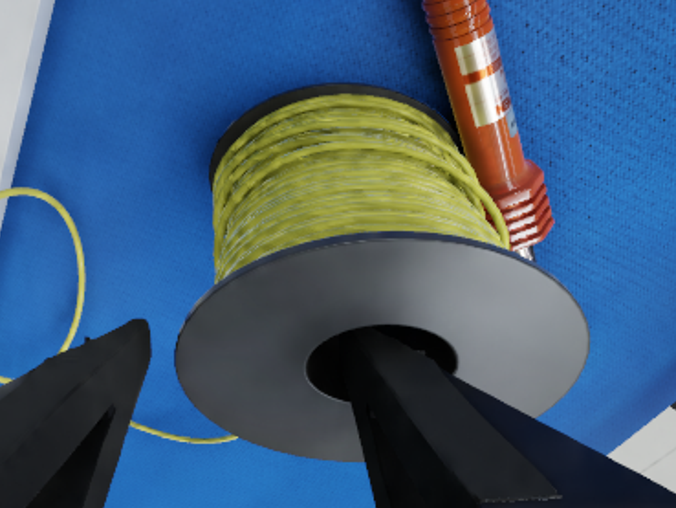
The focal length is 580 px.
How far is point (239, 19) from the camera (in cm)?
17.9
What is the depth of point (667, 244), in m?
0.227
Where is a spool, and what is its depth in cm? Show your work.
Position in the image: (306, 198)
Edges: (214, 247), (585, 317)
Size in the image = √((585 - 214)² + (317 - 247)²) = 378 px
Actual size ≈ 8.5 cm
Distance = focal length × actual size / size in the image = 580 × 8.5 / 378 = 13.0 cm
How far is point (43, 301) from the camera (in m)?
0.246
